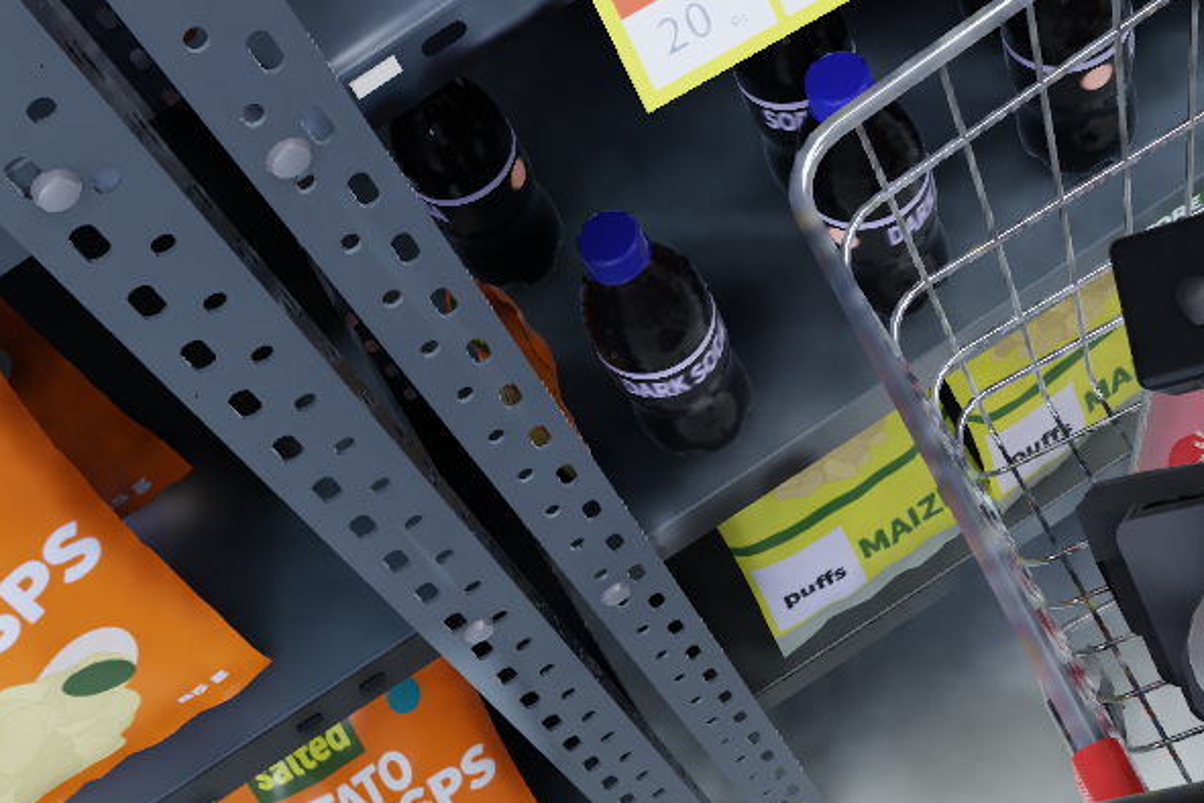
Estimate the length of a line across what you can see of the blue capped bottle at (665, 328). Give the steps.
Physical size ≈ 5.4 cm
Edges: (603, 360), (714, 304)
Apparent size = √((714 - 603)² + (360 - 304)²) = 124 px
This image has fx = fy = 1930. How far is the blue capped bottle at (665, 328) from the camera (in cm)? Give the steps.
Distance = focal length × physical size / apparent size = 1930 × 5.4 / 124 = 84.0 cm
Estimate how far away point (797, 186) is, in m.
0.63
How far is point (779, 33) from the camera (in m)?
0.62
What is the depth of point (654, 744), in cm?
112.3
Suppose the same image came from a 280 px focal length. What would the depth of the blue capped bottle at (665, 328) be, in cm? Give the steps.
Distance = focal length × physical size / apparent size = 280 × 5.4 / 124 = 12.2 cm
